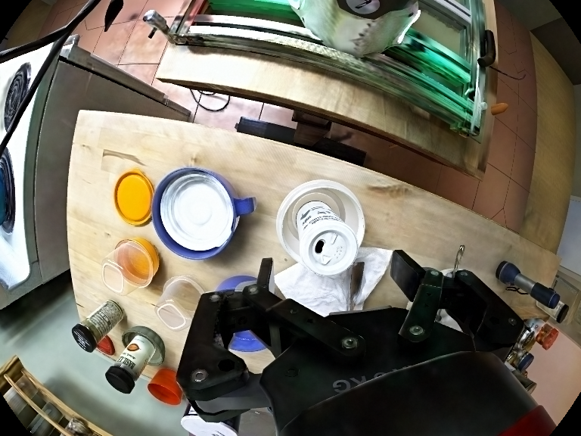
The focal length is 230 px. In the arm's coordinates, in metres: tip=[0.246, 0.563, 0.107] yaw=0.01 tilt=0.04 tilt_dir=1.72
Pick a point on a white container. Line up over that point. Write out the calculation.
White container: at (329, 232)
Spot straight below the gripper: (327, 251)
Offset right in the picture ≈ 0.001 m
Offset up in the picture ≈ 0.016 m
Picture right, in the arm's axes = (cos(yaw), sin(yaw)) = (cos(0.01), sin(0.01)) = (1.000, 0.010)
Picture up, in the arm's axes = (-sin(yaw), cos(yaw)) = (-0.010, 1.000)
Move = offset right × picture right + offset up × picture up = 0.001 × (1.000, 0.010) + 0.016 × (-0.010, 1.000) = (0.001, 0.016) m
Target = tip + move = (0.246, 0.563) + (0.001, 0.016) = (0.247, 0.579) m
Distance to move = √(0.001² + 0.016²) = 0.016 m
Lined up already (within 0.02 m)? 0.016 < 0.02, so yes
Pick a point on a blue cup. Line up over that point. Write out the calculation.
Blue cup: at (247, 207)
Spot straight below the gripper: (327, 251)
Offset right in the picture ≈ -0.077 m
Offset up in the picture ≈ 0.028 m
Picture right, in the arm's axes = (cos(yaw), sin(yaw)) = (cos(0.01), sin(0.01)) = (1.000, 0.010)
Picture up, in the arm's axes = (-sin(yaw), cos(yaw)) = (-0.010, 1.000)
Move = offset right × picture right + offset up × picture up = -0.077 × (1.000, 0.010) + 0.028 × (-0.010, 1.000) = (-0.077, 0.027) m
Target = tip + move = (0.246, 0.563) + (-0.077, 0.027) = (0.169, 0.590) m
Distance to move = √((-0.077)² + 0.027²) = 0.082 m
Lined up already (within 0.02 m)? 0.082 ≥ 0.02, so no
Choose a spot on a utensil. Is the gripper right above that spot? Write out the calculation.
Utensil: at (352, 300)
Spot straight below the gripper: (327, 251)
Offset right in the picture ≈ 0.054 m
Offset up in the picture ≈ -0.115 m
Picture right, in the arm's axes = (cos(yaw), sin(yaw)) = (cos(0.01), sin(0.01)) = (1.000, 0.010)
Picture up, in the arm's axes = (-sin(yaw), cos(yaw)) = (-0.010, 1.000)
Move = offset right × picture right + offset up × picture up = 0.054 × (1.000, 0.010) + (-0.115) × (-0.010, 1.000) = (0.055, -0.114) m
Target = tip + move = (0.246, 0.563) + (0.055, -0.114) = (0.301, 0.449) m
Distance to move = √(0.055² + (-0.114)²) = 0.127 m
Lined up (within 0.02 m)? 0.127 ≥ 0.02, so no
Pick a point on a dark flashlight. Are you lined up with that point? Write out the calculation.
Dark flashlight: at (508, 275)
Spot straight below the gripper: (327, 251)
Offset right in the picture ≈ 0.368 m
Offset up in the picture ≈ -0.111 m
Picture right, in the arm's axes = (cos(yaw), sin(yaw)) = (cos(0.01), sin(0.01)) = (1.000, 0.010)
Picture up, in the arm's axes = (-sin(yaw), cos(yaw)) = (-0.010, 1.000)
Move = offset right × picture right + offset up × picture up = 0.368 × (1.000, 0.010) + (-0.111) × (-0.010, 1.000) = (0.369, -0.107) m
Target = tip + move = (0.246, 0.563) + (0.369, -0.107) = (0.615, 0.456) m
Distance to move = √(0.369² + (-0.107)²) = 0.384 m
Lined up (within 0.02 m)? 0.384 ≥ 0.02, so no
